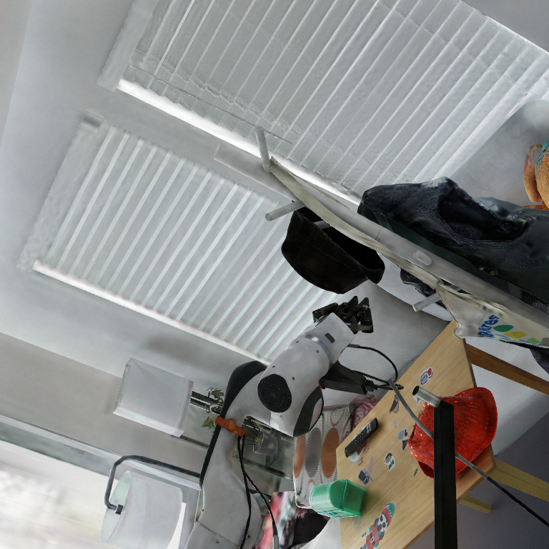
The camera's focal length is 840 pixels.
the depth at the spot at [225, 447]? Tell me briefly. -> It's 1.55 m away.
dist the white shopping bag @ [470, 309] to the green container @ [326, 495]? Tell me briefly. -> About 0.75 m.
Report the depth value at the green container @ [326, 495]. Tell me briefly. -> 2.23 m, roughly.
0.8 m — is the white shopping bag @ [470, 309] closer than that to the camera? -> no
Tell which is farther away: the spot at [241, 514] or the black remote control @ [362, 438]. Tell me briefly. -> Farther: the black remote control @ [362, 438]
